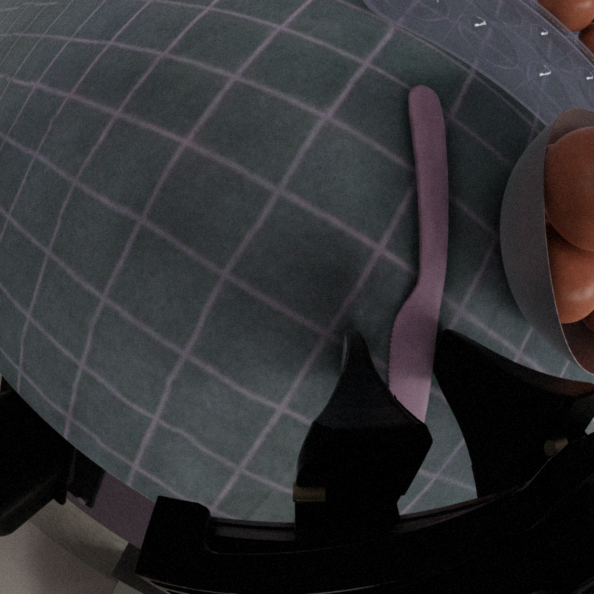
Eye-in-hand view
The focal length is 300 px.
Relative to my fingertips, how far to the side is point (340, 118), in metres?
It comes to 0.024 metres to the left.
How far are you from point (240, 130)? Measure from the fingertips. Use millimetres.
The gap is 115 millimetres.
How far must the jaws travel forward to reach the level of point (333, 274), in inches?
0.4 inches from the fingertips.
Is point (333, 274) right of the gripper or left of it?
Easy: left.
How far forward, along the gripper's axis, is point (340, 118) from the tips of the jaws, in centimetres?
Something like 3.2 centimetres.
